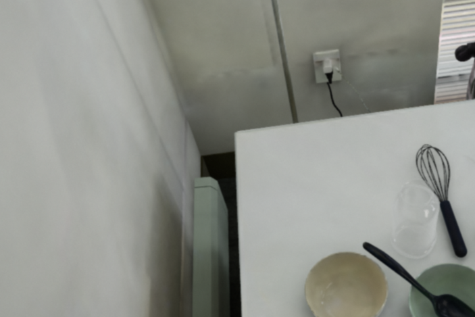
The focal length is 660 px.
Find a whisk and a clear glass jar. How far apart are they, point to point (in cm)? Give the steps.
Whisk: at (450, 215), depth ~ 129.4 cm
Clear glass jar: at (416, 217), depth ~ 116.5 cm
Offset across the image ~ 8.8 cm
Depth offset = 129.4 - 116.5 = 12.9 cm
Straight-line distance = sqrt(offset across the image**2 + depth offset**2) = sqrt(8.8**2 + 12.9**2) = 15.6 cm
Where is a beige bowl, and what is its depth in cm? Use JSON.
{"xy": [346, 301], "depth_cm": 123.7}
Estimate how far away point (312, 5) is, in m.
1.741
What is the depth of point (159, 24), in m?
1.749
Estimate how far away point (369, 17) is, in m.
1.790
